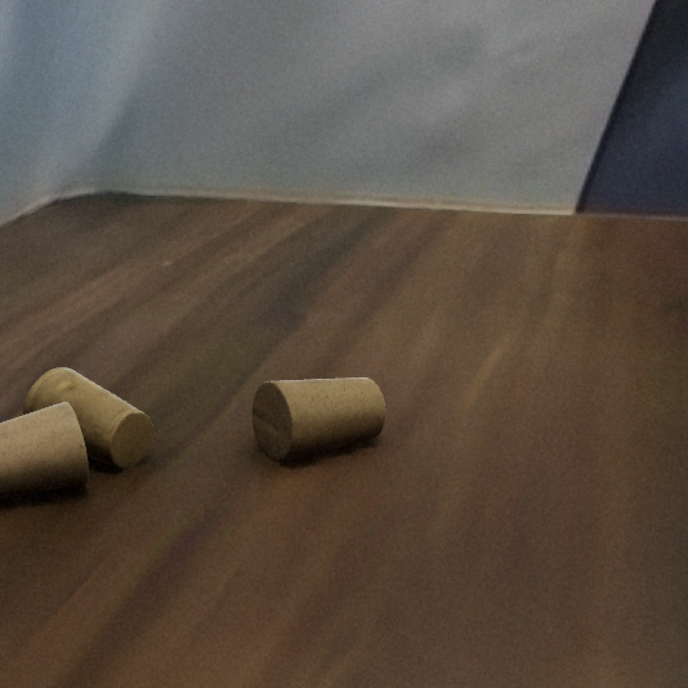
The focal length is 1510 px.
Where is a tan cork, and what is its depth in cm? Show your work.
Location: (28, 441)
Endpoints: (15, 417), (28, 493)
Apparent span = √((28 - 15)² + (493 - 417)²) = 77 px
Physical span ≈ 1.9 cm
Depth = focal length · physical span / apparent span = 1510 · 1.9 / 77 = 37.3 cm
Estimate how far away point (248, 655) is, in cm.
29.7
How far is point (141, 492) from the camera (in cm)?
37.3
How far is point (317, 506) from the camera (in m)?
0.364
